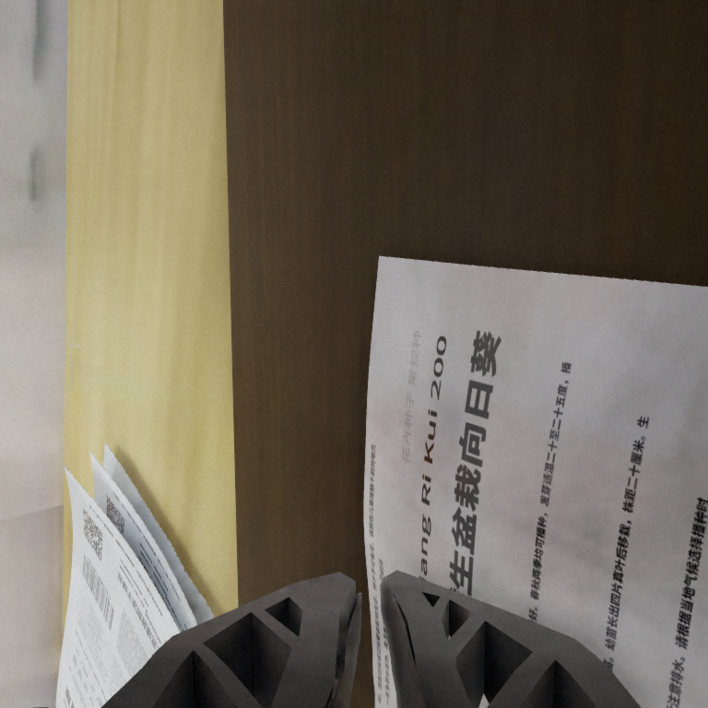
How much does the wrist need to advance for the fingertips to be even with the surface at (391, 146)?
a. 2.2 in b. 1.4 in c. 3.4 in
b.
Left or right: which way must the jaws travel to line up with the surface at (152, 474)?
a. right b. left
b.
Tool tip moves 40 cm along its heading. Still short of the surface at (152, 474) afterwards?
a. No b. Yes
a.
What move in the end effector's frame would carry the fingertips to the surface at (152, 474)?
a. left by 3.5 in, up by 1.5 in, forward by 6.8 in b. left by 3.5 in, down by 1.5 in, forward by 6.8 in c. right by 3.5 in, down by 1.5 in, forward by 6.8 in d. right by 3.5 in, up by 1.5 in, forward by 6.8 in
b.
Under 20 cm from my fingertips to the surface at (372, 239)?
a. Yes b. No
a.
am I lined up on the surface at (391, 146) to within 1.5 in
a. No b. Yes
a.
